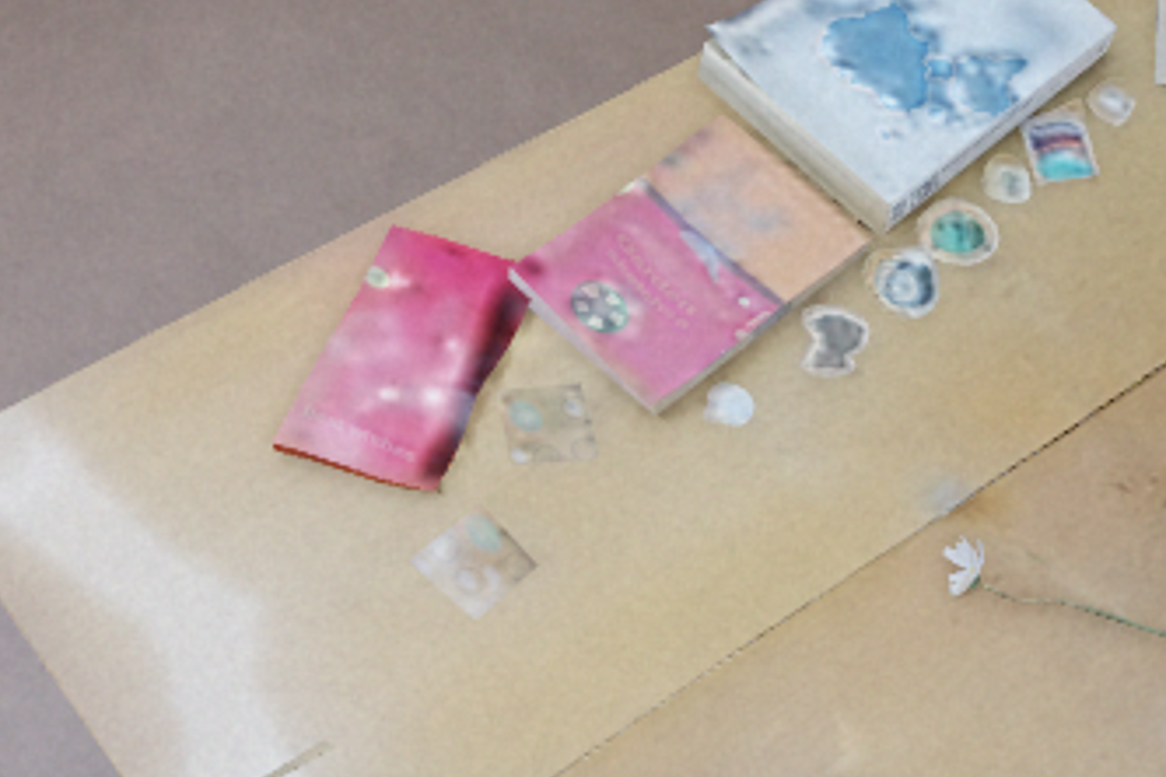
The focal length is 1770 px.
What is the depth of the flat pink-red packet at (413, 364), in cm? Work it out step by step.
True size: about 11.6 cm
Opposite edges: (336, 327), (476, 395)
Size in pixels = sqrt((476 - 336)^2 + (395 - 327)^2) = 156 px
Distance from the camera = focal length * true size / size in pixels = 1770 * 11.6 / 156 = 131.6 cm
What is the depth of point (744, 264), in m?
1.32
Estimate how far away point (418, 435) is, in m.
1.25
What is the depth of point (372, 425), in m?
1.24
